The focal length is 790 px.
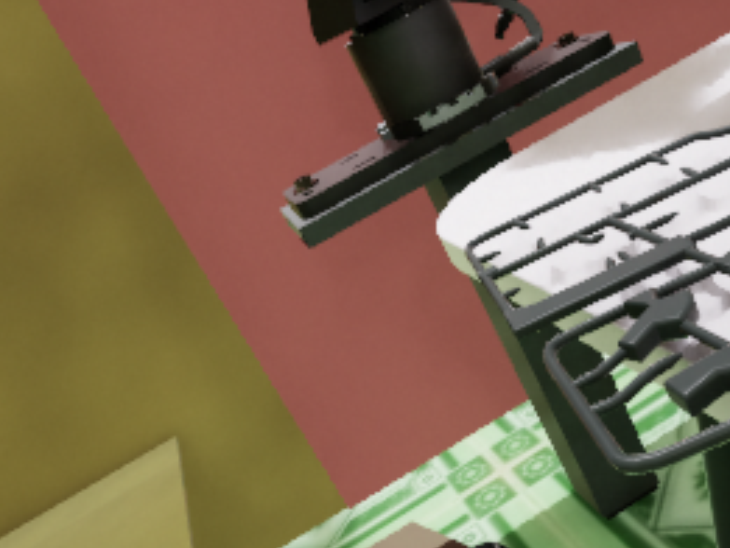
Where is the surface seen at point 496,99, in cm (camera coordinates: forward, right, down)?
(42.4, 7.1, -9.4)

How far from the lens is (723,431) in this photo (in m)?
0.112

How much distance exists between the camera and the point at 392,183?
16.31 inches

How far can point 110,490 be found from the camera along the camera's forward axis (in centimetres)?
60.1

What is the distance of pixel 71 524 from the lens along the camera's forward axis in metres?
0.578

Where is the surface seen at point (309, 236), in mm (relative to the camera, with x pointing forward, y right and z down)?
(410, -28, -19)

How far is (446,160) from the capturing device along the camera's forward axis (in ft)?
1.371

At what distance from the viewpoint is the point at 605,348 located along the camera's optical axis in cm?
18.8

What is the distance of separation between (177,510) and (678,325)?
430 millimetres

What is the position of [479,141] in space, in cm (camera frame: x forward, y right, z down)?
(42.0, 6.1, -7.0)

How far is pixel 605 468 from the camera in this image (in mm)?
501

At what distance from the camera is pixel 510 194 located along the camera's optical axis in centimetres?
30.1

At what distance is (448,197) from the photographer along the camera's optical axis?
0.443m
